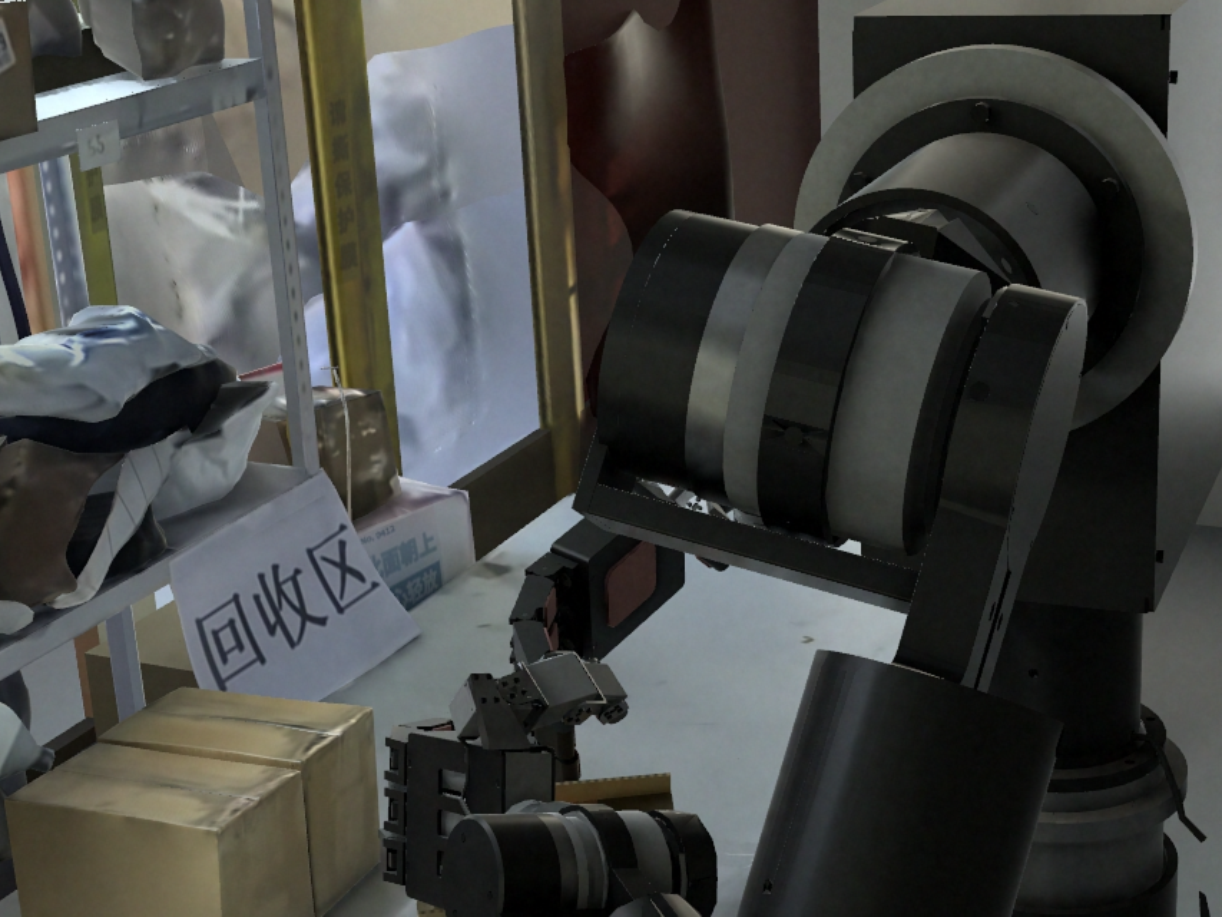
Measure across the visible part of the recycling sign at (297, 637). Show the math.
Actual size ≈ 18.0 cm
Edge pixels: (239, 543), (332, 693)
Apparent size = √((332 − 239)² + (693 − 543)²) = 176 px
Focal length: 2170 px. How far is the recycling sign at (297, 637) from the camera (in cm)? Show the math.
Distance from the camera = focal length × actual size ÷ apparent size = 2170 × 18.0 ÷ 176 = 221.9 cm
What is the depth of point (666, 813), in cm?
116.4
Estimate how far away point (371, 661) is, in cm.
224.9
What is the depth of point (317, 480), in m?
2.261
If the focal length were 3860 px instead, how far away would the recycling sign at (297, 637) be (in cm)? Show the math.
Distance from the camera = focal length × actual size ÷ apparent size = 3860 × 18.0 ÷ 176 = 394.8 cm
